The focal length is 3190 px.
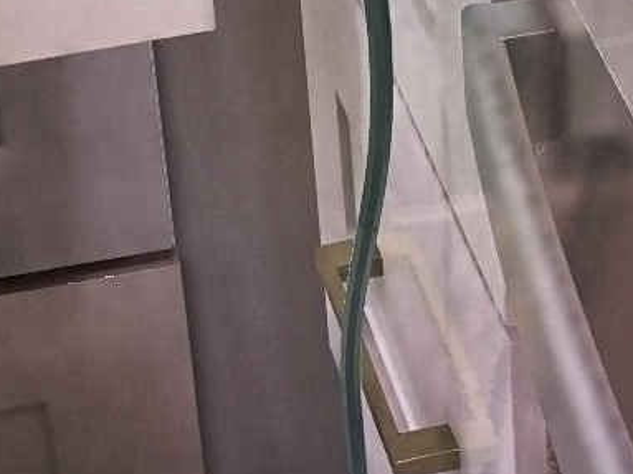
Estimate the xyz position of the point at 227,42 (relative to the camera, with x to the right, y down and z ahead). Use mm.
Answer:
(-43, -93, 1520)

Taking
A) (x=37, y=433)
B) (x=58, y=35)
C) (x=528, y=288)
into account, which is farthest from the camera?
(x=37, y=433)

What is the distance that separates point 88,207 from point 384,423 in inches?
14.33

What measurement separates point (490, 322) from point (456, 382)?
0.090 metres

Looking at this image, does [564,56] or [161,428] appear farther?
[161,428]

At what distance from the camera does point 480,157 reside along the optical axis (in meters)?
0.908

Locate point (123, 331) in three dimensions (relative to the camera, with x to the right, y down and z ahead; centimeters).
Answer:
(-9.7, 4.7, 159.1)

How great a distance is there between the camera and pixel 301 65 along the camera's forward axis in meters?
1.535

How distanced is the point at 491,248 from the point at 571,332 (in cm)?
24.6

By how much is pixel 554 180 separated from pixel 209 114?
0.598m

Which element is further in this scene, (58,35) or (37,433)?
(37,433)

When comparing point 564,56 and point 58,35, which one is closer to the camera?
point 564,56

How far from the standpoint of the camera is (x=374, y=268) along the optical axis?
1314 millimetres

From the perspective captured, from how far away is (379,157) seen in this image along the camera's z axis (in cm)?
102.5

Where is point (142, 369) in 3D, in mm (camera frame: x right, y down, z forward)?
(-88, 67, 1607)

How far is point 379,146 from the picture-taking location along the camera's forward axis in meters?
1.019

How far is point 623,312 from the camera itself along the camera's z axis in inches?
35.11

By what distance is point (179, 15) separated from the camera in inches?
47.58

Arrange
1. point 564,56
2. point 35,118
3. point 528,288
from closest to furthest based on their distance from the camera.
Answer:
point 528,288 → point 564,56 → point 35,118

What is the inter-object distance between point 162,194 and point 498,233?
68.8 cm

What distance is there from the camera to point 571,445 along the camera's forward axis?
0.783m

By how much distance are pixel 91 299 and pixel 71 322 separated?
0.016m

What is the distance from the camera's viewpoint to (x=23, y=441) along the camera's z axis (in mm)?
1622
